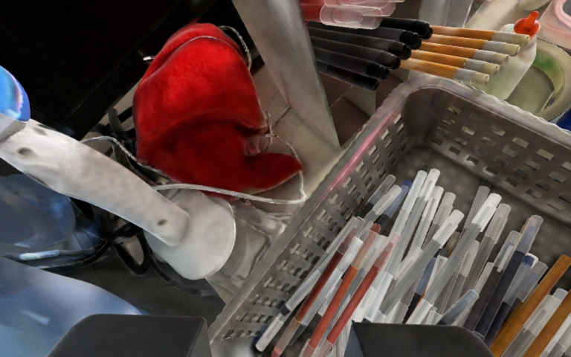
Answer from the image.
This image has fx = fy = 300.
What is the true 3D distance from the red pen at (367,245) to the translucent pen at (494,201) (metres)? Format: JSON
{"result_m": 0.107}

How far is the red cloth at (208,89) from me, looking through this camera (metres)? Format: JSON
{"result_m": 0.259}

Quick one: depth of the translucent pen at (494,201) (metres)? Format: JSON
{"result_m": 0.242}

